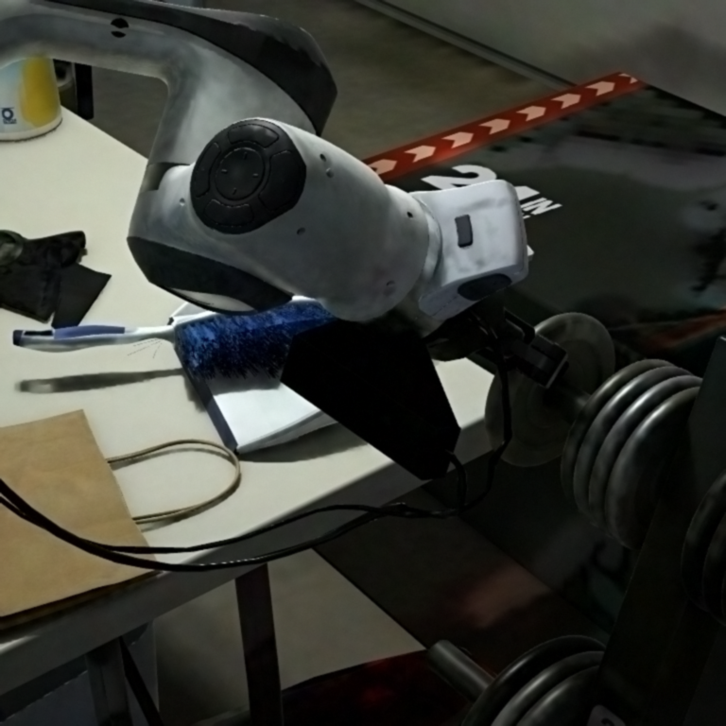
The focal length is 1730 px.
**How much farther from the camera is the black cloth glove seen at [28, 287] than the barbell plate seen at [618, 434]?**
by 0.58m

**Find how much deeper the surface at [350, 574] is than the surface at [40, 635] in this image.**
Estimated 1.39m.

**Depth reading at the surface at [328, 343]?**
The surface at [328, 343] sits about 1.11m away.

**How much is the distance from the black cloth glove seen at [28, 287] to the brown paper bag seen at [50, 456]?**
About 0.29m apart.

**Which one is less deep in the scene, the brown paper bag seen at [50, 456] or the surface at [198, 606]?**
The brown paper bag seen at [50, 456] is nearer.

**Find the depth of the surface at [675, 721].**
Depth: 1.18m.

